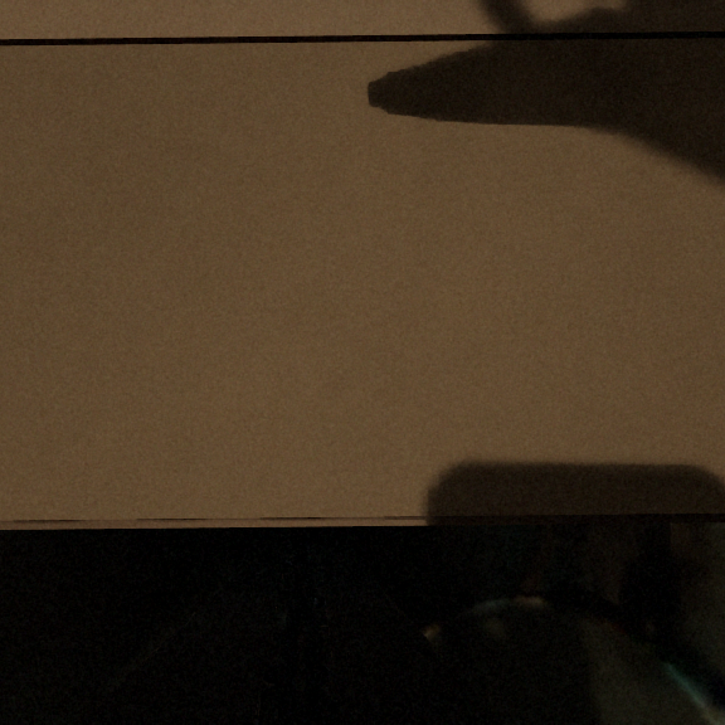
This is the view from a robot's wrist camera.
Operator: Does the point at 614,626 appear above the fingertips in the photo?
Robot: No.
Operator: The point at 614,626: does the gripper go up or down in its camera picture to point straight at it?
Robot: It has to go down to point at the point at 614,626.
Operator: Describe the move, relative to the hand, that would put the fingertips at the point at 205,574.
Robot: 7.2 cm to the left, 18.5 cm down and 13.8 cm forward from the fingertips.
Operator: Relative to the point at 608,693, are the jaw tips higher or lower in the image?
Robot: In the image, the jaw tips appear higher than the point at 608,693.
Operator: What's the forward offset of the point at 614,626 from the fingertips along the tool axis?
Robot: 12.5 cm from the fingertips.
